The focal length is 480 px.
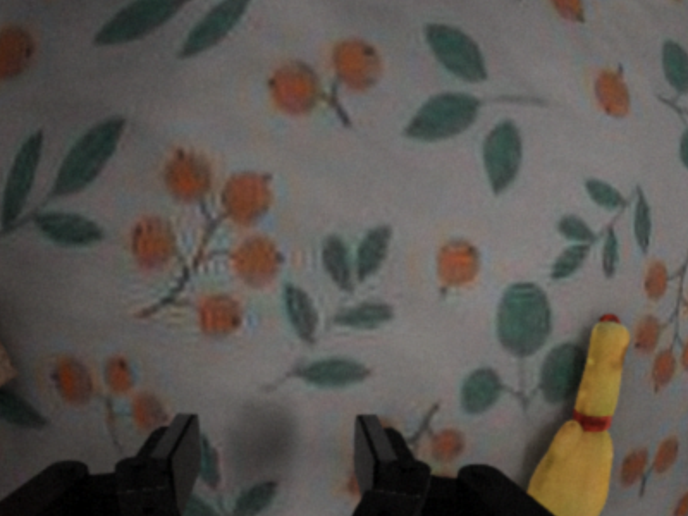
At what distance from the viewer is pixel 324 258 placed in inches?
8.03

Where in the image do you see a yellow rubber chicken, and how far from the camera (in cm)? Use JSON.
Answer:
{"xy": [589, 465], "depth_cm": 19.7}

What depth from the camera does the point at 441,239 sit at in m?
0.210

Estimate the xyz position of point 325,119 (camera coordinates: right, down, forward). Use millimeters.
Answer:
(-7, -59, 200)

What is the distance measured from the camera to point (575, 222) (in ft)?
0.717

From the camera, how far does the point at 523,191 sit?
21.4cm

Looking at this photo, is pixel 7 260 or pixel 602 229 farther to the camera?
pixel 602 229

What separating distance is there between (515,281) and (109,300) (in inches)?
7.26

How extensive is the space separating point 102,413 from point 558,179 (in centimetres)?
24.2

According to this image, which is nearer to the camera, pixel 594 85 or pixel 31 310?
pixel 31 310

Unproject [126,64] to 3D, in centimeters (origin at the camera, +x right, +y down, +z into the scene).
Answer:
(-9.4, -8.8, 18.7)

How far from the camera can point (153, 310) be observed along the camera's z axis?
0.642 ft

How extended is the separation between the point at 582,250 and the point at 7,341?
0.927ft

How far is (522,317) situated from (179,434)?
6.34 inches

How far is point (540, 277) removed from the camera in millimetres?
218

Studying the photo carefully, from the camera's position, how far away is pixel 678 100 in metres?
0.225

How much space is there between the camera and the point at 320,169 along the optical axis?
20.1 cm
